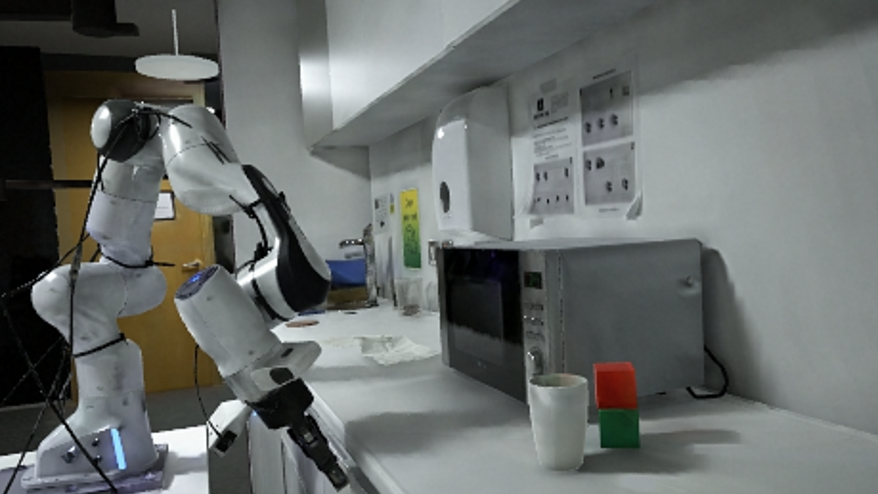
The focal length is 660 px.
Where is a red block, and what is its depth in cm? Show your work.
Location: (613, 395)
Opposite edges: (614, 363), (616, 409)
Apparent size = √((616 - 614)² + (409 - 363)²) = 46 px
Actual size ≈ 5.7 cm
Depth = focal length × actual size / apparent size = 660 × 5.7 / 46 = 81.8 cm
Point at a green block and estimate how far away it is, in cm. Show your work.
Location: (613, 433)
Opposite edges: (618, 409), (620, 448)
Apparent size = √((620 - 618)² + (448 - 409)²) = 39 px
Actual size ≈ 4.9 cm
Depth = focal length × actual size / apparent size = 660 × 4.9 / 39 = 82.9 cm
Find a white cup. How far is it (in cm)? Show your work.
Location: (555, 397)
Opposite edges: (557, 373), (557, 471)
Apparent size = 471 - 373 = 98 px
Actual size ≈ 11.8 cm
Depth = focal length × actual size / apparent size = 660 × 11.8 / 98 = 79.5 cm
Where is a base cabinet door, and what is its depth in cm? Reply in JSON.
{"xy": [280, 483], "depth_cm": 184.9}
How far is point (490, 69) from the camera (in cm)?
159.0
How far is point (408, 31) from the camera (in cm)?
147.8
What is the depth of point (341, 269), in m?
2.813
